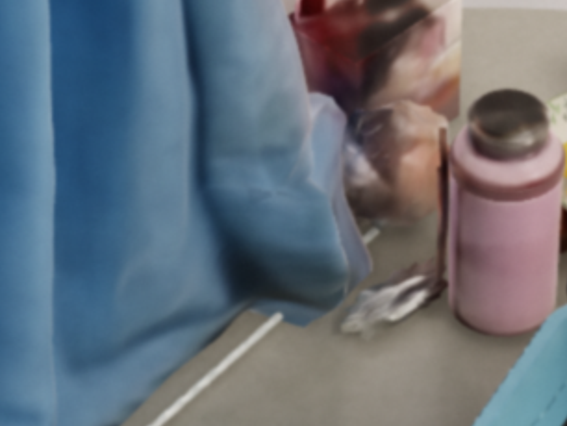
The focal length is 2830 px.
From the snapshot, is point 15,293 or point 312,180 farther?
point 312,180

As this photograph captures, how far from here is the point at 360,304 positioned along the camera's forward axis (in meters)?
2.066

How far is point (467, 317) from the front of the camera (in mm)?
2061

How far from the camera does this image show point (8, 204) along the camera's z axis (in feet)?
5.699

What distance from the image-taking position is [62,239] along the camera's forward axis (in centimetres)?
192.2

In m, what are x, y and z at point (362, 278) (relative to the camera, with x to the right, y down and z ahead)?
(0.059, 0.049, 2.116)

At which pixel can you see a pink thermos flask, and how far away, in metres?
(497, 295), 2.033 metres

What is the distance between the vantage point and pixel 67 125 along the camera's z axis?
6.086 ft

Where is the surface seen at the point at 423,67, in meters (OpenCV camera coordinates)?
(0.108, -0.112, 2.188)

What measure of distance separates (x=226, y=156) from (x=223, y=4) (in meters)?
0.141

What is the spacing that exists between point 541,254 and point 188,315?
0.845 feet

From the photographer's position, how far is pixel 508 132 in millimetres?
1954

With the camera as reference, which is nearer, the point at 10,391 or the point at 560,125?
the point at 10,391

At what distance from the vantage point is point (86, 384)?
2002mm

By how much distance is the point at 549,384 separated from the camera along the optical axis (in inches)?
72.49

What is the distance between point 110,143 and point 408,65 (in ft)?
1.252

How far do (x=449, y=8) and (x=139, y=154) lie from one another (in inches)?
15.34

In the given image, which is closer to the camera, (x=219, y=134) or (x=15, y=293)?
(x=15, y=293)
